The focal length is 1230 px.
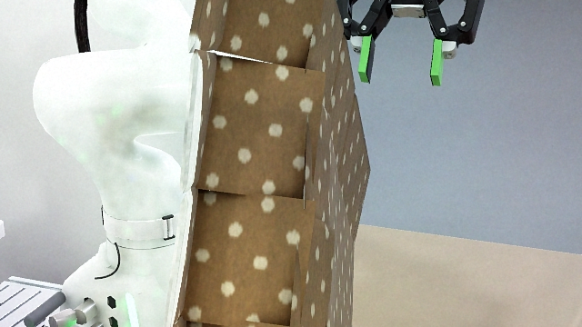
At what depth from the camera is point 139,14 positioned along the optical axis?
1.521 meters

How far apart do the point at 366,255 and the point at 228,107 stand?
88.3 cm

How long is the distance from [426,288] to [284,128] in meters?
0.790

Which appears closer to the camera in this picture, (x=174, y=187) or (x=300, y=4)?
(x=300, y=4)

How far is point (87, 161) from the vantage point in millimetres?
1526

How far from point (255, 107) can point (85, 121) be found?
2.541 feet

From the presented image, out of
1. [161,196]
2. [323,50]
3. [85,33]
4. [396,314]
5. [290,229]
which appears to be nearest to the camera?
[290,229]

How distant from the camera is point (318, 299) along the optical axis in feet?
2.574

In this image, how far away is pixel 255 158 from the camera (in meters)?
0.752

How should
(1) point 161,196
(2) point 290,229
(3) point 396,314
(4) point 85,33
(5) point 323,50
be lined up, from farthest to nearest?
(4) point 85,33 → (1) point 161,196 → (3) point 396,314 → (5) point 323,50 → (2) point 290,229

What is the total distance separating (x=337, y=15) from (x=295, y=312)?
0.702 feet

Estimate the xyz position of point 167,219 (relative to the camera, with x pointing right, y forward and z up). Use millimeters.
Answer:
(-156, 1554, -71)

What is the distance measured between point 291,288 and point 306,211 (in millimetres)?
48

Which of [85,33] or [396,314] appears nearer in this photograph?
[396,314]

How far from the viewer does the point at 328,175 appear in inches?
32.37

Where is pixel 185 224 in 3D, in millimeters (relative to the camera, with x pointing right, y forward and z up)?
(-61, 707, -35)

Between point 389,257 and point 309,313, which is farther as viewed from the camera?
point 389,257

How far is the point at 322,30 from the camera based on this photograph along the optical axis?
31.17 inches

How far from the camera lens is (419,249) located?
1618 millimetres

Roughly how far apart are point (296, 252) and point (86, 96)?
0.789m

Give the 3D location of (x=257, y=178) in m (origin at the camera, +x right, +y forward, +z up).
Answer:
(-0.020, 0.752, -0.009)

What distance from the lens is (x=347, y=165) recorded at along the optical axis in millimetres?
937

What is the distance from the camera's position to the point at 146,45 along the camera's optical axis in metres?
1.521
